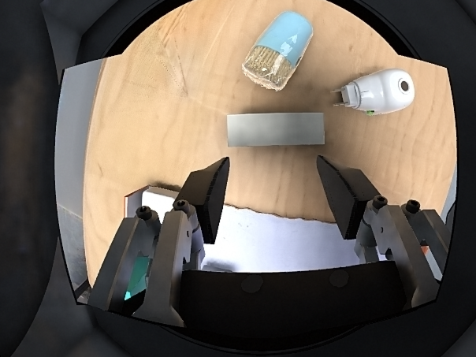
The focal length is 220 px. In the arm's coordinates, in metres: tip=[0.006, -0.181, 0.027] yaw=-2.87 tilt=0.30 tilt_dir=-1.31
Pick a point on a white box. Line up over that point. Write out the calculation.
White box: pixel (265, 124)
Spot straight below the gripper: (268, 150)
Error right in the picture ≈ -0.003 m
Error up in the picture ≈ 0.023 m
Picture right, in the arm's axes = (cos(yaw), sin(yaw)) = (cos(-2.87), sin(-2.87)) = (-0.963, -0.268)
Picture up, in the arm's axes = (-sin(yaw), cos(yaw)) = (0.268, -0.963)
Move = error right · picture right + error up · picture up = -0.003 · (-0.963, -0.268) + 0.023 · (0.268, -0.963) = (0.009, -0.021) m
Target = tip + move = (0.006, -0.181) + (0.009, -0.021) = (0.015, -0.202) m
Length of the move = √(0.009² + (-0.021)²) = 0.023 m
Lined up before the move (within 0.02 m)? 0.023 ≥ 0.02, so no
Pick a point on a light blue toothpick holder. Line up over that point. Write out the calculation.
Light blue toothpick holder: pixel (301, 37)
Spot straight below the gripper: (268, 150)
Error right in the picture ≈ 0.029 m
Error up in the picture ≈ 0.099 m
Picture right, in the arm's axes = (cos(yaw), sin(yaw)) = (cos(-2.87), sin(-2.87)) = (-0.963, -0.268)
Picture up, in the arm's axes = (-sin(yaw), cos(yaw)) = (0.268, -0.963)
Move = error right · picture right + error up · picture up = 0.029 · (-0.963, -0.268) + 0.099 · (0.268, -0.963) = (-0.001, -0.103) m
Target = tip + move = (0.006, -0.181) + (-0.001, -0.103) = (0.005, -0.284) m
Length of the move = √((-0.001)² + (-0.103)²) = 0.103 m
Lined up before the move (within 0.02 m)? 0.103 ≥ 0.02, so no
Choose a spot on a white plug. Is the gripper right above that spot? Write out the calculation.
White plug: pixel (381, 86)
Spot straight below the gripper: (268, 150)
Error right in the picture ≈ 0.094 m
Error up in the picture ≈ 0.057 m
Picture right, in the arm's axes = (cos(yaw), sin(yaw)) = (cos(-2.87), sin(-2.87)) = (-0.963, -0.268)
Picture up, in the arm's axes = (-sin(yaw), cos(yaw)) = (0.268, -0.963)
Move = error right · picture right + error up · picture up = 0.094 · (-0.963, -0.268) + 0.057 · (0.268, -0.963) = (-0.075, -0.080) m
Target = tip + move = (0.006, -0.181) + (-0.075, -0.080) = (-0.069, -0.261) m
Length of the move = √((-0.075)² + (-0.080)²) = 0.110 m
Lined up (within 0.02 m)? 0.110 ≥ 0.02, so no
